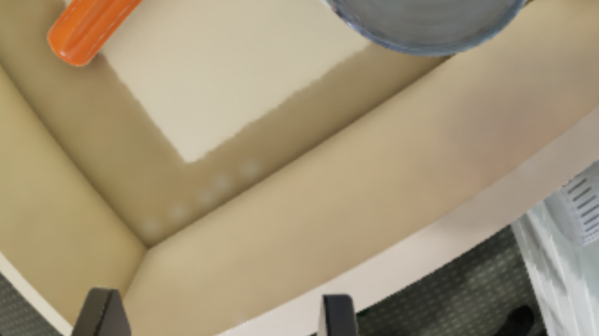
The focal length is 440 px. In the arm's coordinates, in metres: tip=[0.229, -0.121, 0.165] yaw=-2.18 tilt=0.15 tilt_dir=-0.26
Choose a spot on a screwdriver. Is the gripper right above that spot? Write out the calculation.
Screwdriver: at (103, 6)
Spot straight below the gripper: (260, 127)
Error right in the image ≈ -0.078 m
Error up in the image ≈ 0.073 m
Image right, in the arm's axes = (cos(yaw), sin(yaw)) = (cos(-2.18), sin(-2.18)) = (-0.572, -0.820)
Image up, in the arm's axes = (-sin(yaw), cos(yaw)) = (0.820, -0.572)
Move = error right × image right + error up × image up = -0.078 × (-0.572, -0.820) + 0.073 × (0.820, -0.572) = (0.104, 0.022) m
Target = tip + move = (0.229, -0.121) + (0.104, 0.022) = (0.333, -0.099) m
Distance to move = √(0.104² + 0.022²) = 0.106 m
Lined up (within 0.02 m)? 0.106 ≥ 0.02, so no
